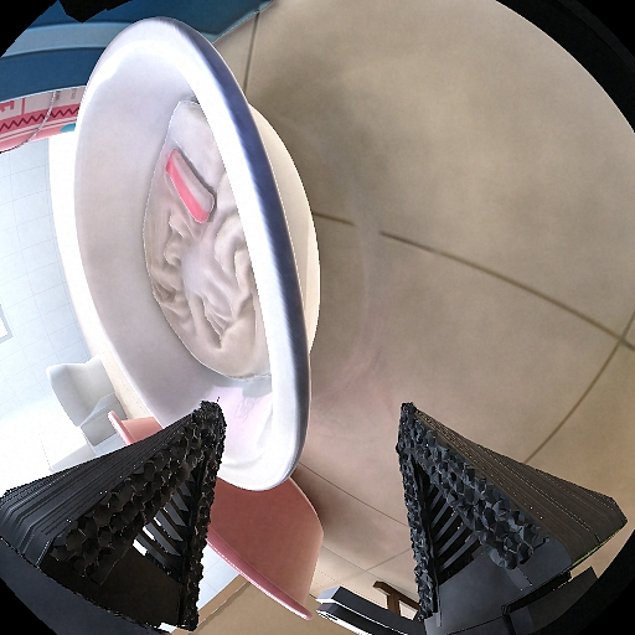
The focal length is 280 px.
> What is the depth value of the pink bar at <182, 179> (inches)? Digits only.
8.1
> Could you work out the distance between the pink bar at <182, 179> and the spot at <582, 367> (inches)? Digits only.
12.9
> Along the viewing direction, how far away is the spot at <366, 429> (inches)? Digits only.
9.4
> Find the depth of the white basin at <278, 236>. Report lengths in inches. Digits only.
2.7
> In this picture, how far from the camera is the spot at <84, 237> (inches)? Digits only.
10.0
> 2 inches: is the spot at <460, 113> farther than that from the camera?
Yes.
